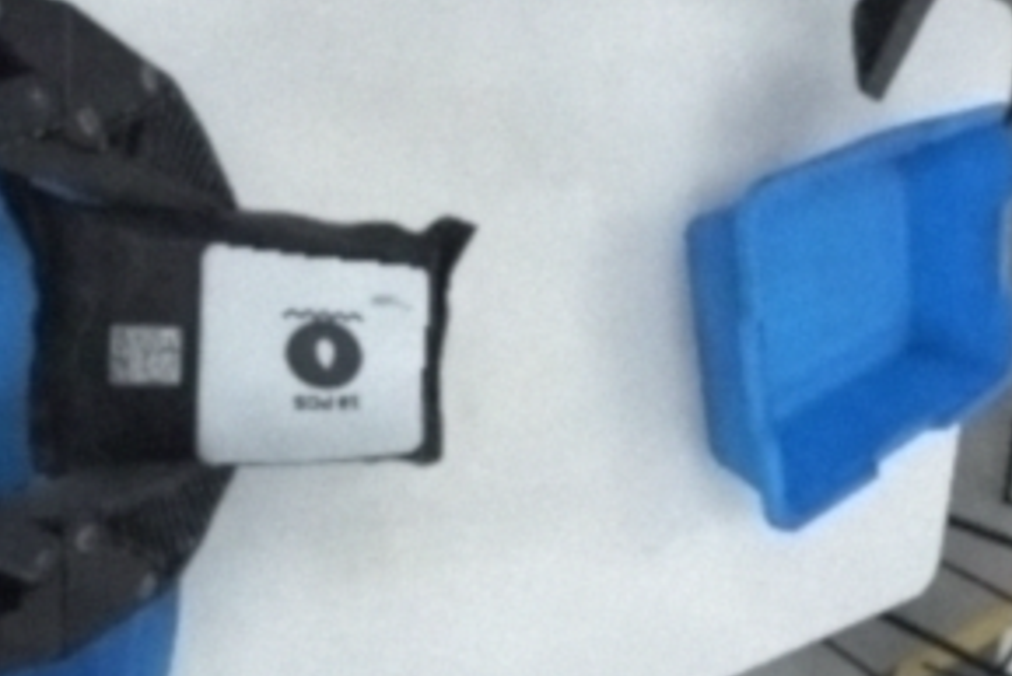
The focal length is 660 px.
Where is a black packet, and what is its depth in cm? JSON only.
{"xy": [281, 288], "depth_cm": 17.3}
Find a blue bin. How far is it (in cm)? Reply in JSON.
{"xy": [849, 267], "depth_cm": 55.2}
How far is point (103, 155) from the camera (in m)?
0.123
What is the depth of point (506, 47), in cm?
36.9
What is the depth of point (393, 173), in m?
0.348
